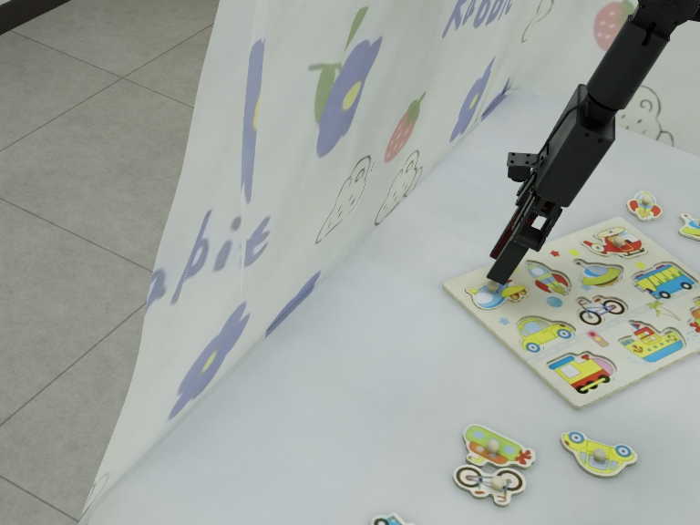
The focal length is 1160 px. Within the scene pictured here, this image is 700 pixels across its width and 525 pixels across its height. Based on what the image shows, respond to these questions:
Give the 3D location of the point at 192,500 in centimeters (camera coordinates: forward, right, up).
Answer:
(105.3, -14.3, -21.7)

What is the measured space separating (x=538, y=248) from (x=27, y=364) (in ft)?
4.155

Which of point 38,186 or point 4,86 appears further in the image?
point 4,86

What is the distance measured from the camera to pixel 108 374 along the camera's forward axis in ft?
7.217

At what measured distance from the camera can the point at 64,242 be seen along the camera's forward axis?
2.491 metres

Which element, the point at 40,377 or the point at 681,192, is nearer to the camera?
the point at 681,192

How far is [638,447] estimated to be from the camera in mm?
1177

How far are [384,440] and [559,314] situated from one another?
295mm

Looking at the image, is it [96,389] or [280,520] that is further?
[96,389]

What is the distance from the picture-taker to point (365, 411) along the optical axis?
1169 millimetres

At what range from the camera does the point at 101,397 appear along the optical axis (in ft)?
7.051

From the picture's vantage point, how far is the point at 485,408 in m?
1.194

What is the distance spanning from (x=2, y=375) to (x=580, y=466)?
52.99 inches

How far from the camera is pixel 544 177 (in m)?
1.203

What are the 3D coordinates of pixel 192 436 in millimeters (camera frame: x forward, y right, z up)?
(1114, -152, -167)

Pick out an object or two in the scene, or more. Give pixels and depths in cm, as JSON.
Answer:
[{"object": "cream wooden vehicle puzzle board", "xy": [622, 317], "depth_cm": 132.9}]

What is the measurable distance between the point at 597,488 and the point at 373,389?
0.245 meters

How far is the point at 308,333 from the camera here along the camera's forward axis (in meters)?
1.251
